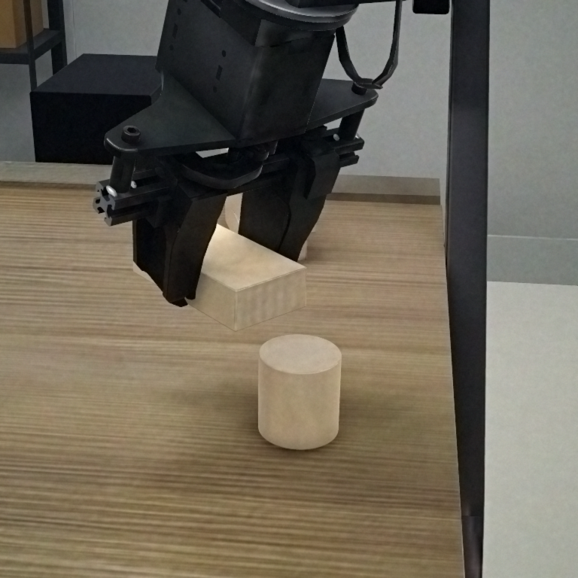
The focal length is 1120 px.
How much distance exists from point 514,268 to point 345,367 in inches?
74.55

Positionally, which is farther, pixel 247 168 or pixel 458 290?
pixel 458 290

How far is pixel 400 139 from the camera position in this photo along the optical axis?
2.204m

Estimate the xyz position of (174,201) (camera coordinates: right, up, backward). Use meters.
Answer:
(-0.034, 0.026, -0.336)

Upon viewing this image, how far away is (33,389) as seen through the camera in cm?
42.2

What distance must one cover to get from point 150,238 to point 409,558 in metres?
0.130

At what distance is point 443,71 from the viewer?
2141mm

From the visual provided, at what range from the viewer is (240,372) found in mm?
436

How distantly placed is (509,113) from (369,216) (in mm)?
1640

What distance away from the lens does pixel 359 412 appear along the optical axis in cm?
40.9

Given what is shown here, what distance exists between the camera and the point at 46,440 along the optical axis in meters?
0.389

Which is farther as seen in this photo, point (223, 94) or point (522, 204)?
point (522, 204)

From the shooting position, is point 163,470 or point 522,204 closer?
point 163,470

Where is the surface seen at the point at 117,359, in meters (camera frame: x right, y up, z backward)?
(-0.068, -0.028, -0.444)

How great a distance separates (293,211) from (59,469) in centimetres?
11.6

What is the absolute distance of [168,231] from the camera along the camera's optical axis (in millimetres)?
342

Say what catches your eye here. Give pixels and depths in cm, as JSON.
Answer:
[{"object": "wooden cylinder", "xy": [308, 382], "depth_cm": 37.4}, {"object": "wooden block", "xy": [273, 286], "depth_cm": 36.1}]

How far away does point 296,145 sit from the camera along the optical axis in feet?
1.199
